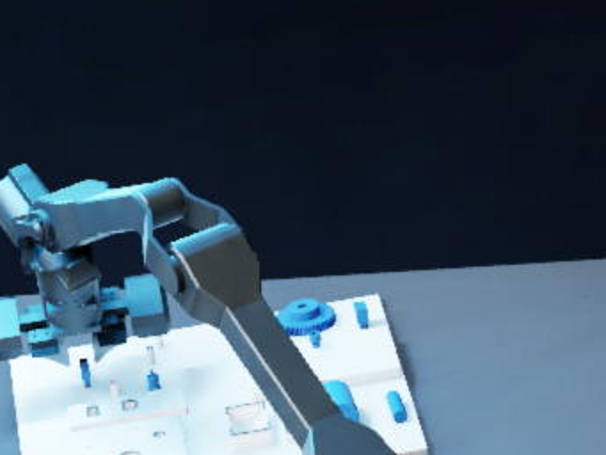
The camera sees point (464,272) at a depth of 15 feet.
The range from the camera to point (576,425) is 14 feet.
Point (134,4) appears at a camera distance of 17 feet.
The distance from point (265,118) to point (576,425) is 3 feet.
Relative to the camera, point (265,118) sits at a depth of 17 feet.
The depth of point (493,383) is 15 feet.
